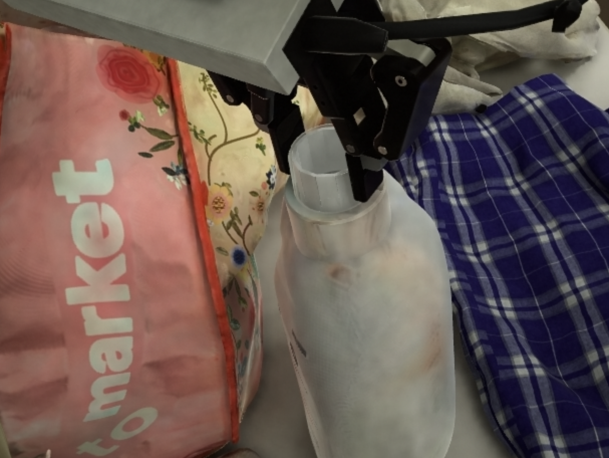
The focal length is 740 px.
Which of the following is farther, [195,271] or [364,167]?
[195,271]

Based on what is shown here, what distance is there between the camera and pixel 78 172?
1.682ft

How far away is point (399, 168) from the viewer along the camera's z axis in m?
0.770

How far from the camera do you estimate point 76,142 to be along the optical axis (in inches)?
20.17

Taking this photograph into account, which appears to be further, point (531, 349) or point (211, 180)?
point (531, 349)

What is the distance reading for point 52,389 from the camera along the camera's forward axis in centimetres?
50.2

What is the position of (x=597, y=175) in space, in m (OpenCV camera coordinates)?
(0.279, -0.051, 0.711)

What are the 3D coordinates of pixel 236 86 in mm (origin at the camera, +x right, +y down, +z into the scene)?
(-36, -74, 381)

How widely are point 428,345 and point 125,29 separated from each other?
0.278 meters

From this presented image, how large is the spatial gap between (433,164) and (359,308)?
1.186 ft

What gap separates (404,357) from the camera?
1.410 ft

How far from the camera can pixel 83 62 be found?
1.679ft

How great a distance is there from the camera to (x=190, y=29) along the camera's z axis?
0.211m

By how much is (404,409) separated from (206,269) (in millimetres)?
164

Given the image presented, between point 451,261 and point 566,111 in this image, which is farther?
point 566,111

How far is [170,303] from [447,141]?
372 millimetres

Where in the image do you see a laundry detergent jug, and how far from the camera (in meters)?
(364, 336), 0.424 meters

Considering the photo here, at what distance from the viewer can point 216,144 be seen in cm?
58.0
